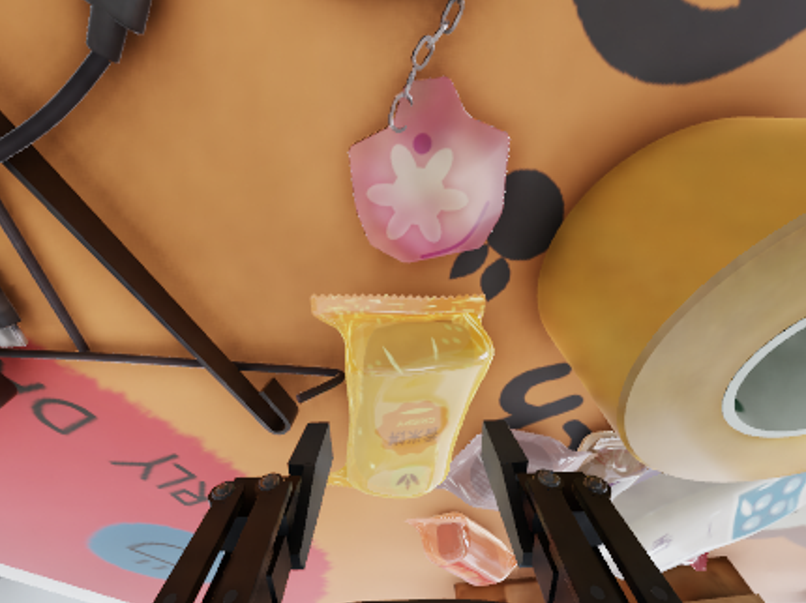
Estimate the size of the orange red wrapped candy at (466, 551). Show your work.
True size ≈ 6.1 cm
Edges: (417, 518), (505, 577)
Apparent size = √((505 - 417)² + (577 - 518)²) = 106 px
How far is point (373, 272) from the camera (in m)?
0.099
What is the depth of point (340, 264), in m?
0.097
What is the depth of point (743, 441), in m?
0.071
